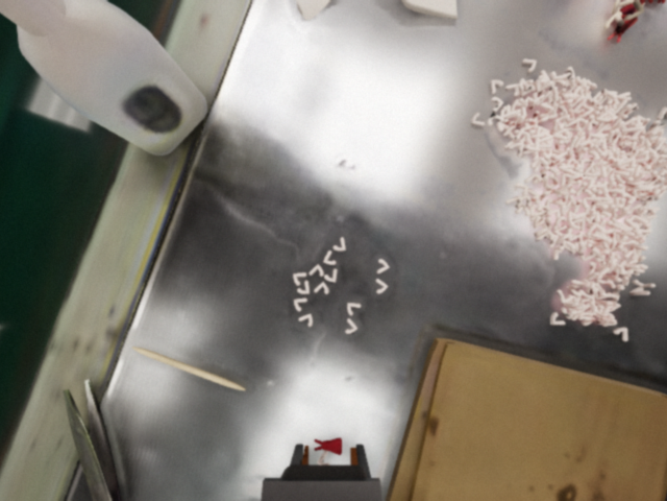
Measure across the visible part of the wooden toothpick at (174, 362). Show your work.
True span: about 6.6 cm
Edges: (132, 347), (244, 389)
Apparent span = sqrt((244 - 132)^2 + (389 - 347)^2) = 120 px
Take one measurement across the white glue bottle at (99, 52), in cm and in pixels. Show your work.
True span: about 3.9 cm
Edges: (59, 95), (133, 17)
Apparent span = sqrt((133 - 59)^2 + (95 - 17)^2) = 108 px
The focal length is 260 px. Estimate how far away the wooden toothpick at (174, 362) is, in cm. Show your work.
Distance = focal length * true span / apparent span = 260 * 6.6 / 120 = 14.3 cm
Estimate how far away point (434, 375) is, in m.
0.137
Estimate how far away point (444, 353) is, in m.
0.134
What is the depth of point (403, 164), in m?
0.146
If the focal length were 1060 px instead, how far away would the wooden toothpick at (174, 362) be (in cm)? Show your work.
Distance = focal length * true span / apparent span = 1060 * 6.6 / 120 = 58.3 cm
